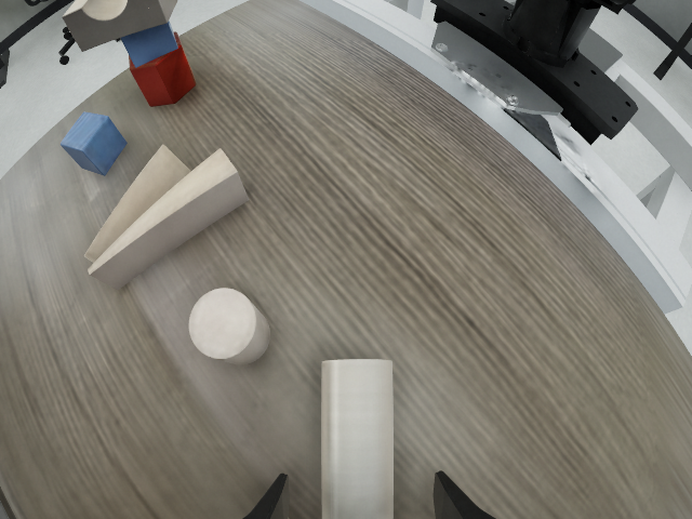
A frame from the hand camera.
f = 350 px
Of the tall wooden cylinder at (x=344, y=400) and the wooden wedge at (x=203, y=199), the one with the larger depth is the wooden wedge.
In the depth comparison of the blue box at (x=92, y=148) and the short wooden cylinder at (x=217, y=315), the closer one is the short wooden cylinder.
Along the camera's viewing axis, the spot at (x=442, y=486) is 0.098 meters out.
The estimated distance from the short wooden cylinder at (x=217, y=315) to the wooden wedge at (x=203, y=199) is 0.060 meters.
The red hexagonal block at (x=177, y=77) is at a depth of 0.200 meters.
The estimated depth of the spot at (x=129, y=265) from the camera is 0.157 meters.
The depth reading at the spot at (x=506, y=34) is 0.223 meters.
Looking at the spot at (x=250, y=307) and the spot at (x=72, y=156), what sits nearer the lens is the spot at (x=250, y=307).
